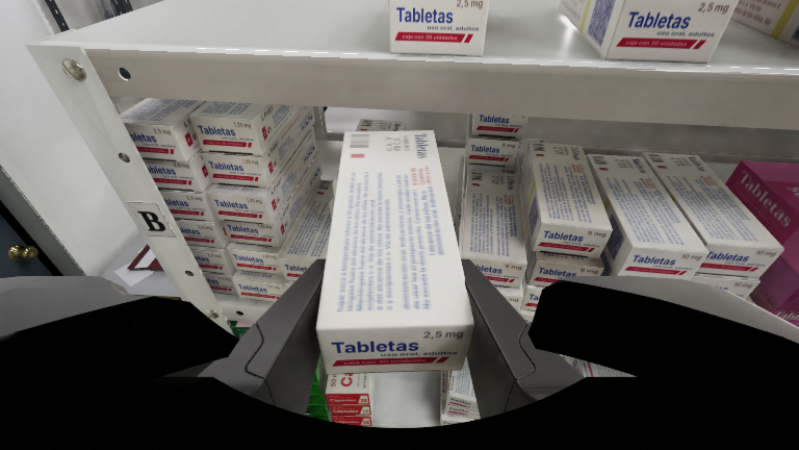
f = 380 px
the white medicine carton located at (x=178, y=174) horizontal offset from tool tip (inches): left by 5.8
the white medicine carton located at (x=178, y=174) along-axis offset from the fingertips (inches): 5.2
